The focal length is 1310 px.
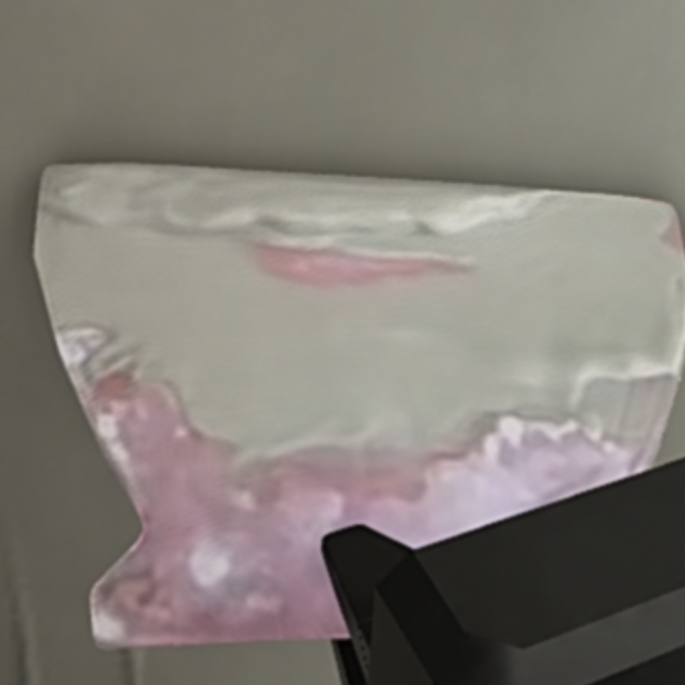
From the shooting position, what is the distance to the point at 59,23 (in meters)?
0.34

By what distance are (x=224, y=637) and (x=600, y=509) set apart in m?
0.12

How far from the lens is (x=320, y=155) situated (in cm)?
35.8

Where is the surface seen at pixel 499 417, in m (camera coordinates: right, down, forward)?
(0.039, 0.019, 0.321)

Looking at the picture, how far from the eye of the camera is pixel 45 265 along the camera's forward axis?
33.3 cm

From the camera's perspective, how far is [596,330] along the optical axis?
0.34 m

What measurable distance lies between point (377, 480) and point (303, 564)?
27mm

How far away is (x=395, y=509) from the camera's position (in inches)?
12.06

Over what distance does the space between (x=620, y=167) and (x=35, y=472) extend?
7.58 inches

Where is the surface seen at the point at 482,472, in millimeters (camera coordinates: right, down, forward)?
(34, 31, 313)

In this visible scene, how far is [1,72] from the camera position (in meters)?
0.34

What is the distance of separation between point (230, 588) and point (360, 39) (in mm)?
146

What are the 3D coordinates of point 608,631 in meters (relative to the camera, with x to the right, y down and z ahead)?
(0.037, 0.040, 0.177)

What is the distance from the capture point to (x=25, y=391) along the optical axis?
384 mm

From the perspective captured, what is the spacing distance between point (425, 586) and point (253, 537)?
12.4 cm

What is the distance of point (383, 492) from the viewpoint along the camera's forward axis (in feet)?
1.01

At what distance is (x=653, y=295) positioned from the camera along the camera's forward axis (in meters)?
0.35
